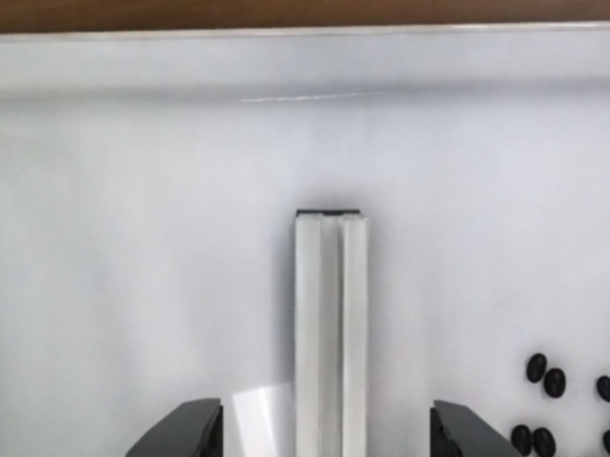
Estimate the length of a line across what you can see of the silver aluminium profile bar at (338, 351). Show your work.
Actual size ≈ 2.0 cm
Edge pixels: (294, 351), (368, 351)
Size in pixels = 368 - 294 = 74 px
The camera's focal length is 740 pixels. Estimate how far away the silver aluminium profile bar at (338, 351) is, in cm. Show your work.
Depth = focal length * actual size / size in pixels = 740 * 2.0 / 74 = 20.0 cm
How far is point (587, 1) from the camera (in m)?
0.22
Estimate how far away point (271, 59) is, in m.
0.20
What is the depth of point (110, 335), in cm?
22.3
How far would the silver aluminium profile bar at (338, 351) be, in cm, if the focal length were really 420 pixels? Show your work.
Depth = focal length * actual size / size in pixels = 420 * 2.0 / 74 = 11.4 cm
